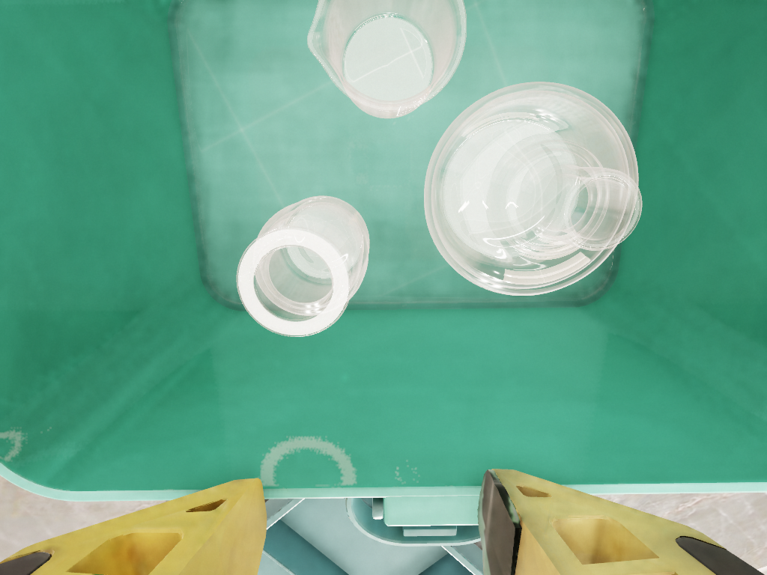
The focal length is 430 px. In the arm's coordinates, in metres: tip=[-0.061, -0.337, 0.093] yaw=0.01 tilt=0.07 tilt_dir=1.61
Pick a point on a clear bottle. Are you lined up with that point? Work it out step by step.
Clear bottle: at (282, 269)
Where the gripper would land: (376, 303)
Offset right in the picture: about -0.042 m
Offset up in the picture: about 0.023 m
Picture right, in the arm's axes = (cos(yaw), sin(yaw)) = (cos(0.01), sin(0.01)) = (1.000, 0.010)
Picture up, in the arm's axes = (-sin(yaw), cos(yaw)) = (-0.010, 1.000)
Move = offset right * picture right + offset up * picture up = -0.042 * (1.000, 0.010) + 0.023 * (-0.010, 1.000) = (-0.042, 0.023) m
New position = tip + move = (-0.061, -0.337) + (-0.042, 0.023) = (-0.103, -0.314) m
Length of the move = sqrt((-0.042)^2 + 0.023^2) = 0.048 m
Lined up (within 0.02 m)? 0.048 >= 0.02, so no
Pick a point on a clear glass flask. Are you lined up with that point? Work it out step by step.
Clear glass flask: at (548, 195)
Where the gripper would land: (376, 303)
Offset right in the picture: about 0.051 m
Offset up in the picture: about 0.058 m
Picture right, in the arm's axes = (cos(yaw), sin(yaw)) = (cos(0.01), sin(0.01)) = (1.000, 0.010)
Picture up, in the arm's axes = (-sin(yaw), cos(yaw)) = (-0.010, 1.000)
Move = offset right * picture right + offset up * picture up = 0.051 * (1.000, 0.010) + 0.058 * (-0.010, 1.000) = (0.050, 0.059) m
New position = tip + move = (-0.061, -0.337) + (0.050, 0.059) = (-0.011, -0.278) m
Length of the move = sqrt(0.050^2 + 0.059^2) = 0.077 m
Lined up (within 0.02 m)? 0.077 >= 0.02, so no
